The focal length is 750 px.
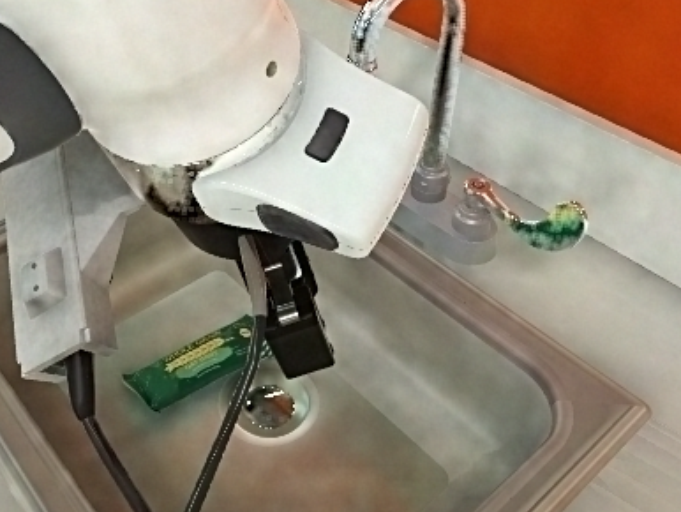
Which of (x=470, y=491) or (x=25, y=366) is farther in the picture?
(x=470, y=491)

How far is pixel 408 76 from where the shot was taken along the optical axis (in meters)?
0.74

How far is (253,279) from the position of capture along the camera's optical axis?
296 mm

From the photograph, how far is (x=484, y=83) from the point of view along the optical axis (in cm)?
67.8

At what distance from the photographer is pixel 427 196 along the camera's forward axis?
655mm

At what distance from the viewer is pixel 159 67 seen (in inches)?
8.13

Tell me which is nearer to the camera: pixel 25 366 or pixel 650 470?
pixel 25 366

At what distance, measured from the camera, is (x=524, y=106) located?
0.66 metres

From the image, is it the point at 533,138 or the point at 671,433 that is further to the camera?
the point at 533,138

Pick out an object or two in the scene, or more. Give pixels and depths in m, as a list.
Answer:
- faucet handle [560, 230]: 0.547 m
- faucet spout [367, 23]: 0.496 m
- green snack bar [191, 373]: 0.649 m

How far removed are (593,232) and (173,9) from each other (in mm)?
548

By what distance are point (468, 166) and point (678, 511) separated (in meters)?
0.36

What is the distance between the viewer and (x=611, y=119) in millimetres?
622

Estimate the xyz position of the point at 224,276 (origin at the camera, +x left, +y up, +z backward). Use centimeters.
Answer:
(12.0, -2.1, -76.9)

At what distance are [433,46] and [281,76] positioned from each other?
488 millimetres

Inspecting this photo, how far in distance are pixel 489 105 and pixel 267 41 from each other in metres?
0.48

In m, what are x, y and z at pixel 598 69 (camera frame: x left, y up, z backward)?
(-0.207, 0.150, -0.608)

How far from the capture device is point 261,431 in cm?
64.9
